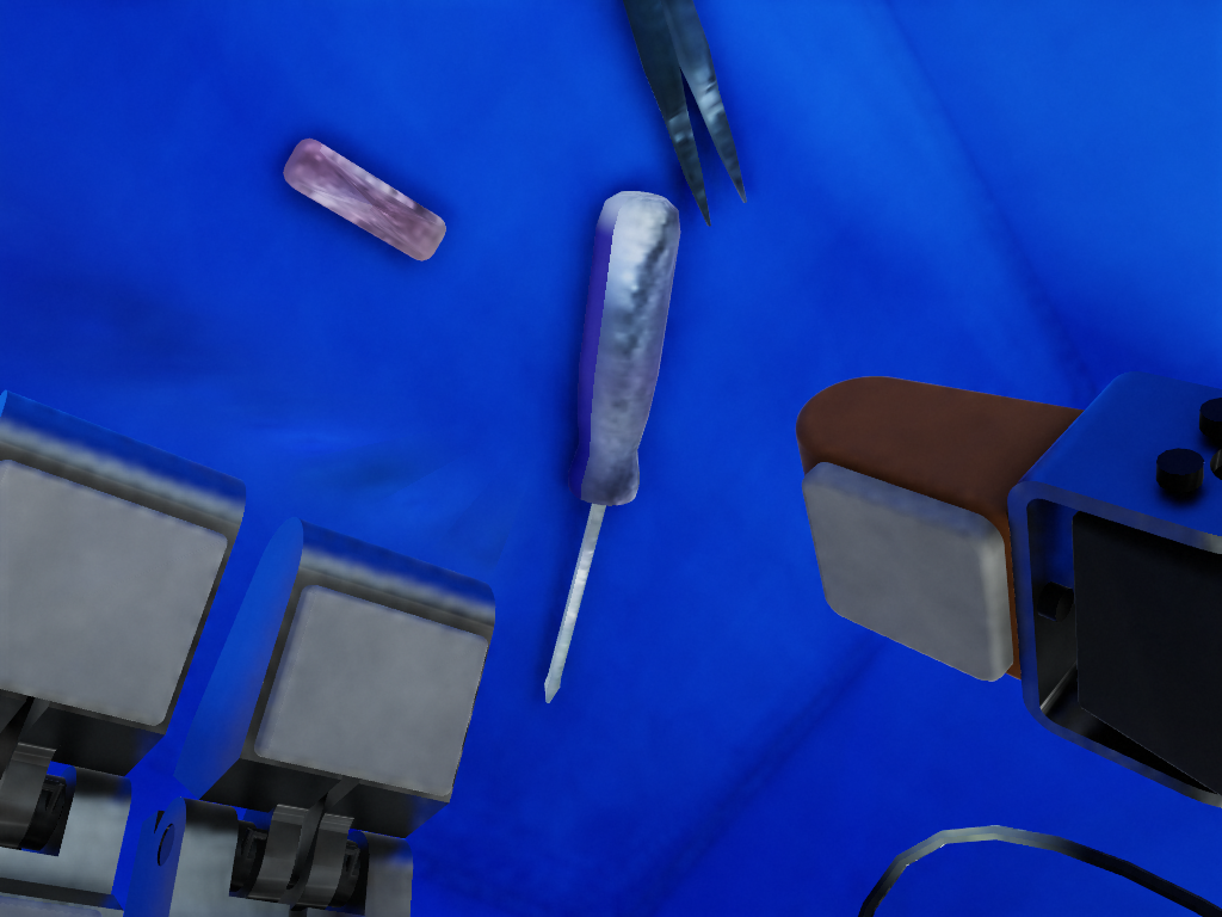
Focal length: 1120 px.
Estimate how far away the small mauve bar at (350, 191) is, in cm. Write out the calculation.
Real span ≈ 4.8 cm
Endpoints: (290, 155), (439, 244)
Apparent span = √((439 − 290)² + (244 − 155)²) = 174 px
Depth = focal length × real span / apparent span = 1120 × 4.8 / 174 = 30.9 cm
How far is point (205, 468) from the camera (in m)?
0.14
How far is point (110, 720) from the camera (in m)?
0.12
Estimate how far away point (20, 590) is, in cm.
11.9
